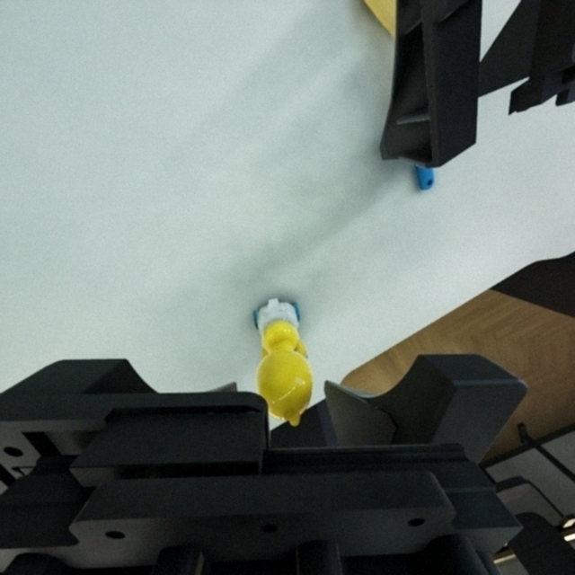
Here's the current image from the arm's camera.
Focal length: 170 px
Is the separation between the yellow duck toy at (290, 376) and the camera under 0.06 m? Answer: No.
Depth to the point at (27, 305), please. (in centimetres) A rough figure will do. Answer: 19 cm.
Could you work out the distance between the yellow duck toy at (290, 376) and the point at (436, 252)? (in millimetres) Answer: 236 mm.
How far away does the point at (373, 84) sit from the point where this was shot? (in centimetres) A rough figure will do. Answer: 15 cm.
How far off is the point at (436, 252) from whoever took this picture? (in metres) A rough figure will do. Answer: 0.22 m.
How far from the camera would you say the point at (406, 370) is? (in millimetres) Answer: 1494 mm.
